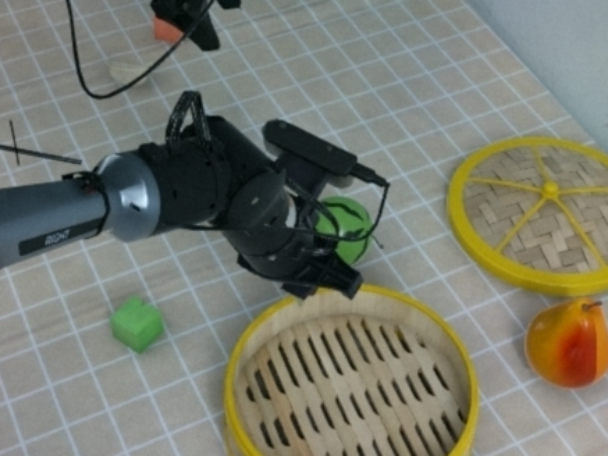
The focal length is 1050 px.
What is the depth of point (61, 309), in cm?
102.4
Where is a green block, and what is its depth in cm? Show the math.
Pixel: (145, 324)
Edge pixels: (119, 341), (154, 307)
Size in the image = sqrt((154 - 119)^2 + (341 - 307)^2) = 49 px
Real size: about 4.7 cm
Depth = focal length * real size / size in the image = 1050 * 4.7 / 49 = 100.7 cm
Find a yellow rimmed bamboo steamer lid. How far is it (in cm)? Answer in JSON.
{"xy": [573, 234], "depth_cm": 107.6}
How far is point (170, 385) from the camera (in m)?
0.965
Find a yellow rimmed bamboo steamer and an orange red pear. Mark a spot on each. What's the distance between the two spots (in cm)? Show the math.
Yellow rimmed bamboo steamer: pixel (427, 351), depth: about 96.8 cm
Orange red pear: pixel (568, 359), depth: about 93.2 cm
Offset across the image: about 12.1 cm
Depth offset = 96.8 - 93.2 = 3.6 cm
Distance = sqrt(offset across the image^2 + depth offset^2) = sqrt(12.1^2 + 3.6^2) = 12.6 cm
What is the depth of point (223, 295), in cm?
104.2
